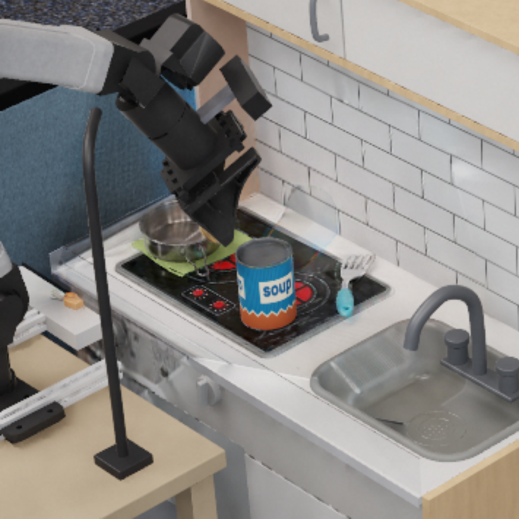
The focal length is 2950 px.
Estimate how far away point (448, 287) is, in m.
3.098
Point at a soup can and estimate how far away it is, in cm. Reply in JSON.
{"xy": [269, 258], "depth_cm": 325.9}
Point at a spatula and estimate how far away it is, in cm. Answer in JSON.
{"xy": [347, 303], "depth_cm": 330.6}
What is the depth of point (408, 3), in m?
3.050
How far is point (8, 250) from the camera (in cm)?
350.0
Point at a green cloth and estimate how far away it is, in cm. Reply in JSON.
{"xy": [138, 246], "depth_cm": 344.1}
